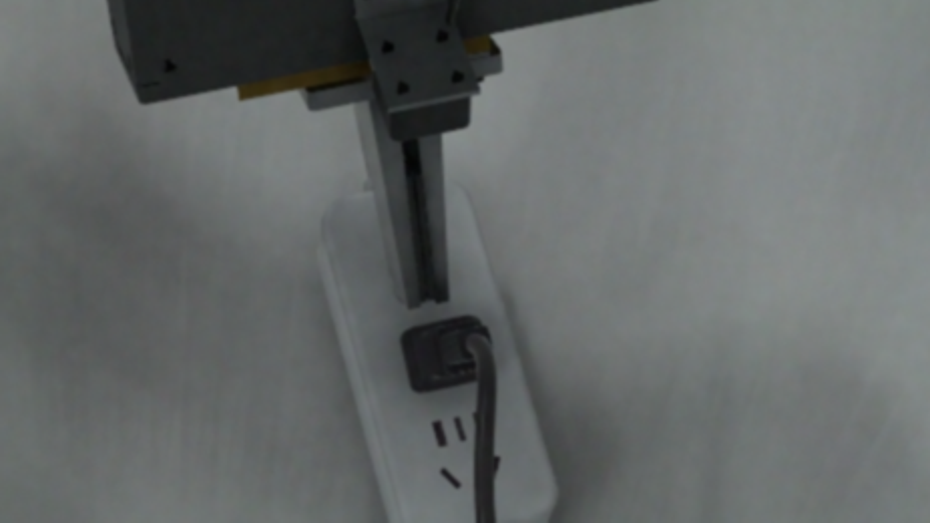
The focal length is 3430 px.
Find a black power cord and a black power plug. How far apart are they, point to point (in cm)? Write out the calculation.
Black power cord: pixel (485, 351), depth: about 99.8 cm
Black power plug: pixel (428, 371), depth: about 103.7 cm
Difference in the image plane: about 1.9 cm
Depth difference = 103.7 - 99.8 = 3.9 cm
Distance = sqrt(difference in the image plane^2 + depth difference^2) = sqrt(1.9^2 + 3.9^2) = 4.3 cm
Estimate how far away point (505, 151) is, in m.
1.12
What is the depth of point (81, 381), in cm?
107.3
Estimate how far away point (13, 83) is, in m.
1.11
